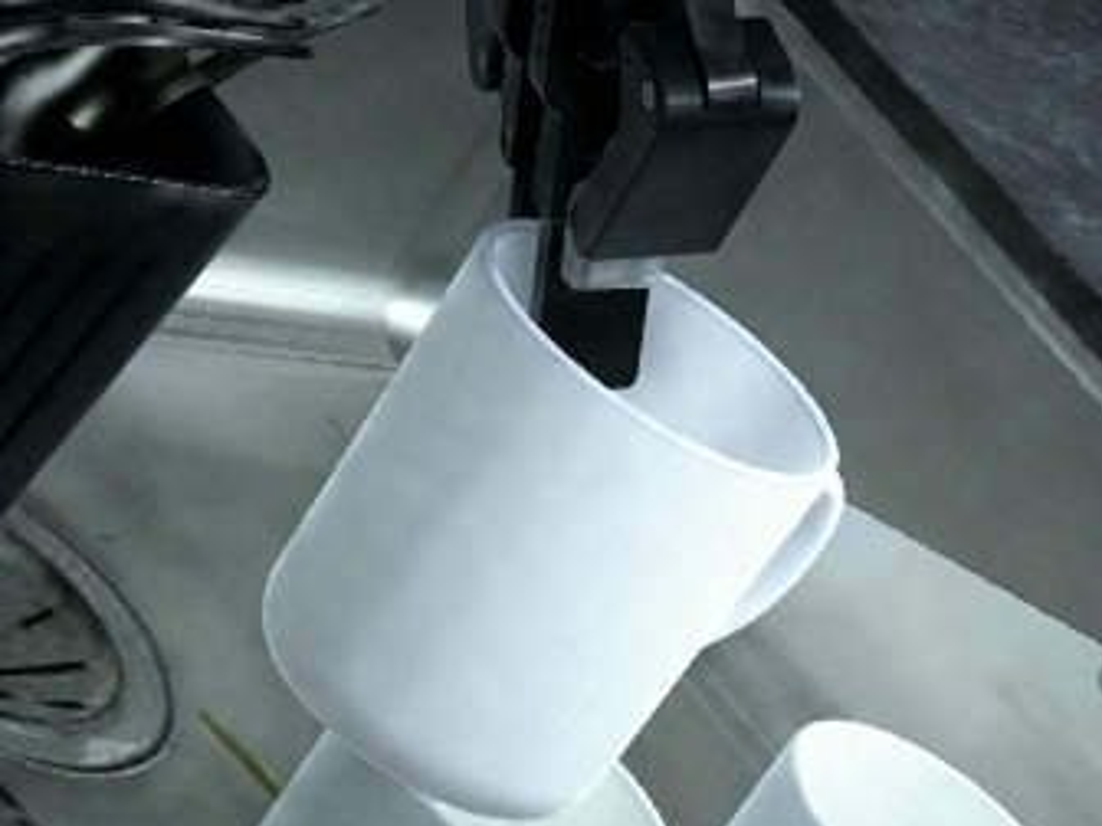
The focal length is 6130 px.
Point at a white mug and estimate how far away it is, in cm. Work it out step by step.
Location: (683, 493)
Endpoints: (364, 422), (715, 642)
Apparent size = sqrt((715 - 364)**2 + (642 - 422)**2) = 414 px
True size ~ 7.7 cm
Depth = focal length * true size / apparent size = 6130 * 7.7 / 414 = 114.0 cm
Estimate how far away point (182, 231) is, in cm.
86.0
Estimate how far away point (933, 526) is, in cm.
155.3
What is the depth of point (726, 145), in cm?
109.2
